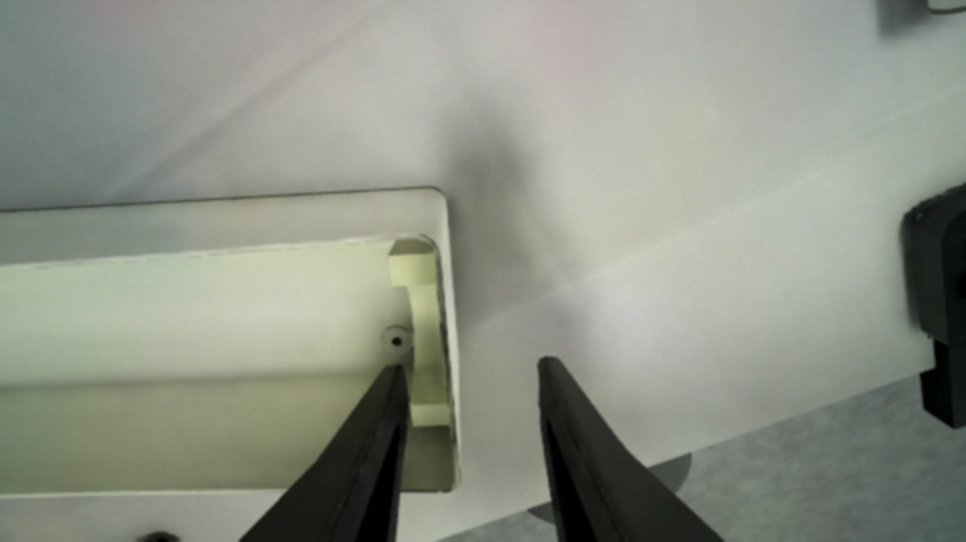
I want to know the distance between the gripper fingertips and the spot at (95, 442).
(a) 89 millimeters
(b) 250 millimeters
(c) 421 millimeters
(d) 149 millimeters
(d)
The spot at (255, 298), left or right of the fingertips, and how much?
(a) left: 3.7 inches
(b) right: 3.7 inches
(a)
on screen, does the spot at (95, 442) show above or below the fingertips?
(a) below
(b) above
(a)
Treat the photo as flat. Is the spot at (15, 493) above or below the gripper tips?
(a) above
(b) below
(b)
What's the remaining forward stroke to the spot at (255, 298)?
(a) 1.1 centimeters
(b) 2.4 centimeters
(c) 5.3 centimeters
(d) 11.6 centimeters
(c)
